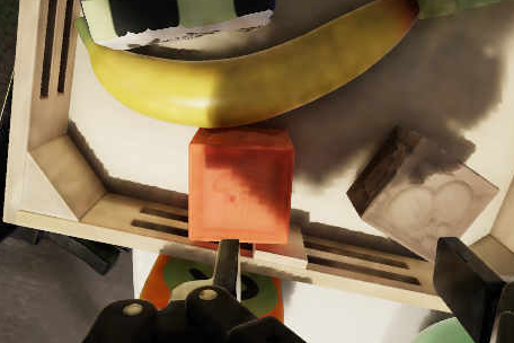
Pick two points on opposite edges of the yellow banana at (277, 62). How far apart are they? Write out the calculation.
Physical size: about 15.3 cm
Endpoints: (96, 76), (385, 54)
Size in pixels = sqrt((385 - 96)^2 + (76 - 54)^2) = 290 px
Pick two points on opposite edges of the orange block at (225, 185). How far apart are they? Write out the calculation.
Physical size: about 5.3 cm
Endpoints: (188, 185), (291, 185)
Size in pixels = 291 - 188 = 103 px
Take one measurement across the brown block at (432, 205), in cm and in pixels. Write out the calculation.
Physical size: about 7.1 cm
Endpoints: (370, 161), (467, 230)
Size in pixels = sqrt((467 - 370)^2 + (230 - 161)^2) = 119 px
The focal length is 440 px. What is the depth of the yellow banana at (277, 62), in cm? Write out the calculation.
Depth = focal length * physical size / size in pixels = 440 * 15.3 / 290 = 23.2 cm
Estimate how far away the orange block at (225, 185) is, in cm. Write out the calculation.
Depth = focal length * physical size / size in pixels = 440 * 5.3 / 103 = 22.6 cm
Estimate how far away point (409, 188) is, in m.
0.235
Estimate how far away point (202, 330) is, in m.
0.109
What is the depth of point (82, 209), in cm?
24.5
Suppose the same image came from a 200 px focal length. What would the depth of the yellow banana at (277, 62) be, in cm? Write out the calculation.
Depth = focal length * physical size / size in pixels = 200 * 15.3 / 290 = 10.6 cm
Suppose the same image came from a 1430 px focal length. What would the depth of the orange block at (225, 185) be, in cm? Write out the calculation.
Depth = focal length * physical size / size in pixels = 1430 * 5.3 / 103 = 73.6 cm
